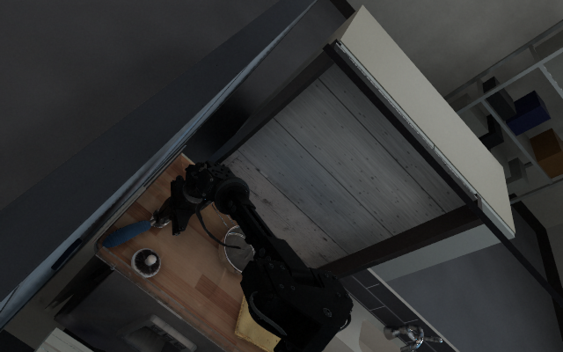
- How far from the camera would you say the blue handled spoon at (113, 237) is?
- 2 feet
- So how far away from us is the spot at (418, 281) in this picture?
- 7 feet
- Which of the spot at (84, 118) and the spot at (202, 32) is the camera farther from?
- the spot at (202, 32)
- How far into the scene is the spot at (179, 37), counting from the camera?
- 6 feet
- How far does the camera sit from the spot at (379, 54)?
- 4 feet
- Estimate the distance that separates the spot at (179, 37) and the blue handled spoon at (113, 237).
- 5 feet
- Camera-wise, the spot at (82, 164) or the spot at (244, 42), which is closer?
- the spot at (82, 164)
